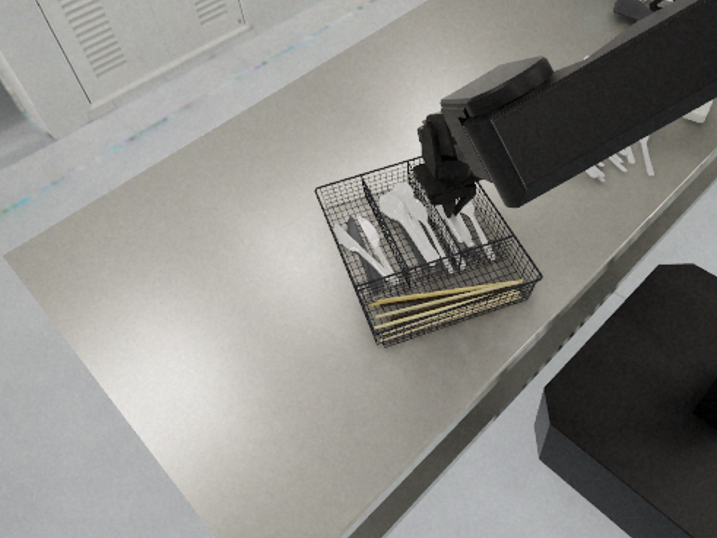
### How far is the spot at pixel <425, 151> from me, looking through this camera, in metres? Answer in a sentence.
Its depth is about 0.89 m.

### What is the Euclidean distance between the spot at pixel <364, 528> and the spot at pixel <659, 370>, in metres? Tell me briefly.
Around 0.75 m.

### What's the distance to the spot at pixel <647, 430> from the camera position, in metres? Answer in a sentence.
Its depth is about 1.34 m.

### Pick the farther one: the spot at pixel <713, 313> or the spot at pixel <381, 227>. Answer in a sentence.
The spot at pixel <713, 313>, it's more distant.

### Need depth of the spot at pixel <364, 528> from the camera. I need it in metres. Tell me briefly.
Close to 1.31 m.

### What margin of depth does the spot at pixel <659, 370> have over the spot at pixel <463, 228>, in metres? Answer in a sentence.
The spot at pixel <659, 370> sits 0.40 m further back.

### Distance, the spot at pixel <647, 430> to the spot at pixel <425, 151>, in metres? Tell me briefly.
Roughly 0.86 m.

